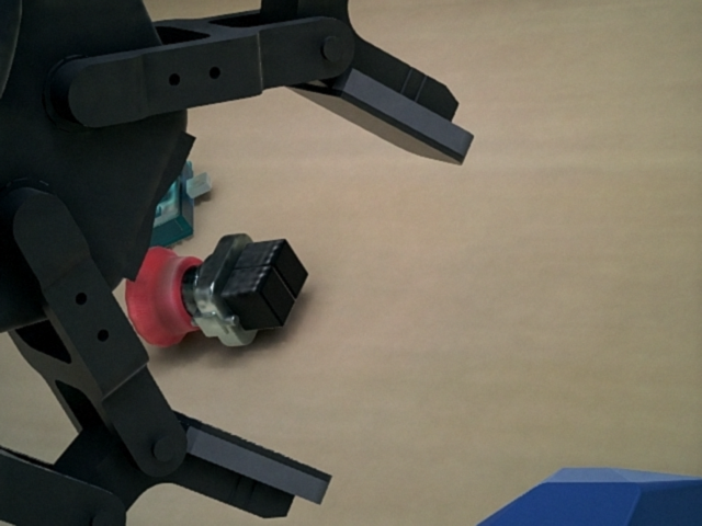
(1) Depth order question: does the point at (x=65, y=229) come after the point at (x=278, y=308) going away from the camera? Write 1 for yes and 0 for no.
Solution: 0
(2) Depth order question: does the point at (x=586, y=55) come after the point at (x=695, y=393) going away from the camera? Write 1 for yes and 0 for no.
Solution: 1
(3) Find the depth of the point at (x=378, y=447).
Solution: Somewhere near 901 mm.
(4) I want to know how far the point at (x=530, y=364) is from the camera.
Solution: 891 mm or so.
(5) how far apart the point at (x=586, y=55) and the point at (x=474, y=467)
Solution: Straight line: 218 mm.
